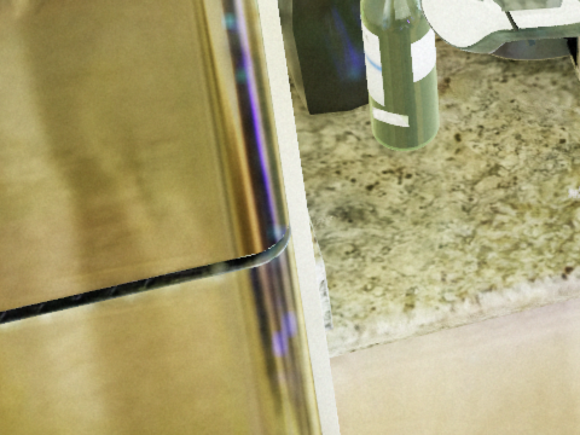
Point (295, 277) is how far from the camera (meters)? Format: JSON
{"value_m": 2.54}

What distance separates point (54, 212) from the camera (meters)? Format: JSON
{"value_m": 2.37}

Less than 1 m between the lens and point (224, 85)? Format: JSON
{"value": false}

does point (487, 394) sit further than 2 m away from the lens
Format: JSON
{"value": true}

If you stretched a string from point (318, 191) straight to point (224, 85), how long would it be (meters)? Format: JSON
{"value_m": 0.67}

